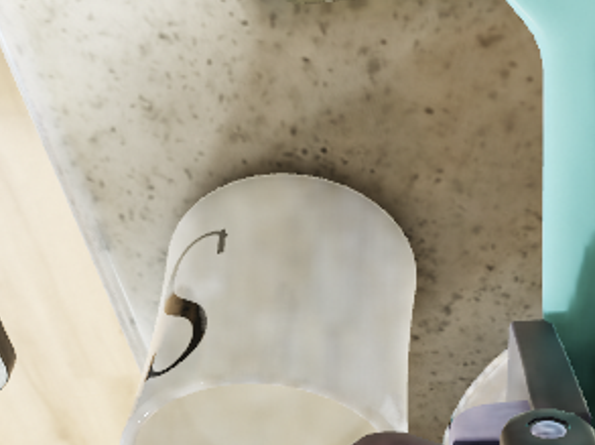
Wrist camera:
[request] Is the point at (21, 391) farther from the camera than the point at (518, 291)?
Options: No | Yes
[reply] Yes
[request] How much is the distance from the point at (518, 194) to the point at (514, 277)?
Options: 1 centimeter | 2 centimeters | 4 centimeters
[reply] 4 centimeters
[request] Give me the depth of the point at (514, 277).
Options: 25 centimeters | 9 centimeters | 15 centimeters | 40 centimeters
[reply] 40 centimeters
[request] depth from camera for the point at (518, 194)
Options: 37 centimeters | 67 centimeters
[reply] 37 centimeters
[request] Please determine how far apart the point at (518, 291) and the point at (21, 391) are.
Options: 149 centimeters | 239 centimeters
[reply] 149 centimeters
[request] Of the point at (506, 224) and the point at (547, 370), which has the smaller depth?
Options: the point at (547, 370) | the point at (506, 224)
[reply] the point at (547, 370)
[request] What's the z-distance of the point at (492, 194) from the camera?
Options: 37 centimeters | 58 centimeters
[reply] 37 centimeters
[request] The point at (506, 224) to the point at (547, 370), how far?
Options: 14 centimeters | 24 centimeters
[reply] 24 centimeters
